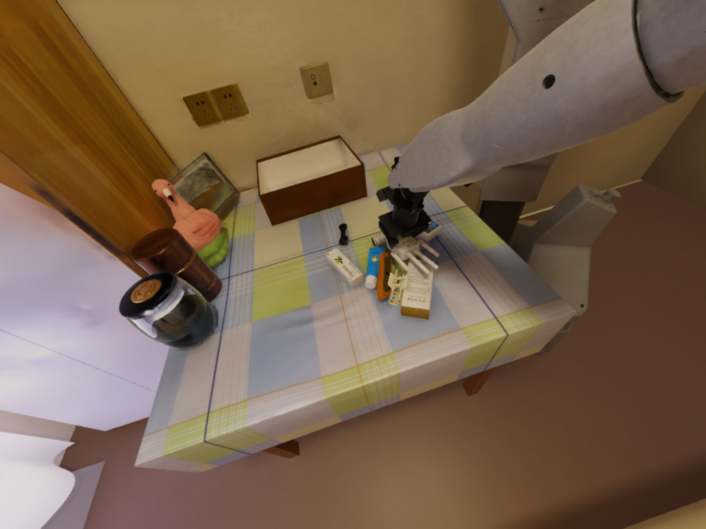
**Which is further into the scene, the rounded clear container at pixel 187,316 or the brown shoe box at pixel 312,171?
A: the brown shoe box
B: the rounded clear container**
A

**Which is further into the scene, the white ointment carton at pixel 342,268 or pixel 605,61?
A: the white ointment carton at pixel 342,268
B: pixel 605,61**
A

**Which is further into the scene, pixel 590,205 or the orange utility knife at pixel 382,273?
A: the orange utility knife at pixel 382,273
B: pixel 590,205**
B

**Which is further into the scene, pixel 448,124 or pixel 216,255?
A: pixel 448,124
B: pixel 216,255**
B

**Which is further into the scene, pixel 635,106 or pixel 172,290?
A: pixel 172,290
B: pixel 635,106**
A

